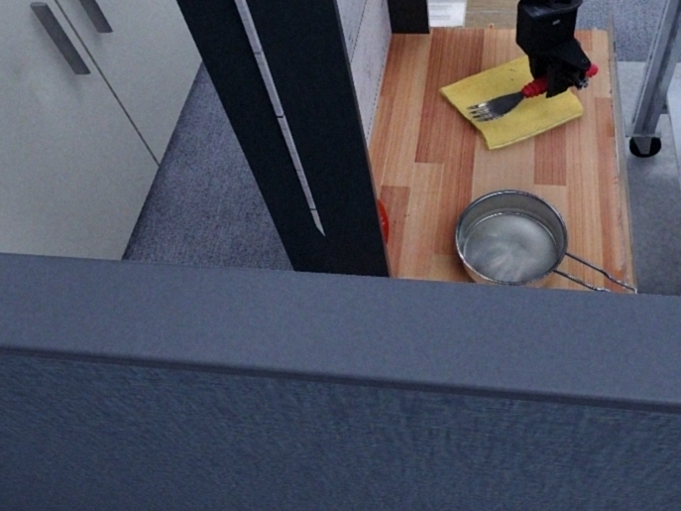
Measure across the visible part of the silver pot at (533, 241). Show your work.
True span ≈ 7.3 cm
Edge pixels: (545, 282), (550, 203)
Apparent span = √((550 − 545)² + (282 − 203)²) = 79 px
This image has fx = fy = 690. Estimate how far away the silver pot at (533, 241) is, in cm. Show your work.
Distance from the camera = focal length × true span ÷ apparent span = 690 × 7.3 ÷ 79 = 63.8 cm
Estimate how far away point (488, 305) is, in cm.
34.3
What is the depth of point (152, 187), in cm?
144.2
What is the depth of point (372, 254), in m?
0.578
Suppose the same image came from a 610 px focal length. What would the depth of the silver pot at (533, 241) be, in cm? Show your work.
Distance from the camera = focal length × true span ÷ apparent span = 610 × 7.3 ÷ 79 = 56.4 cm
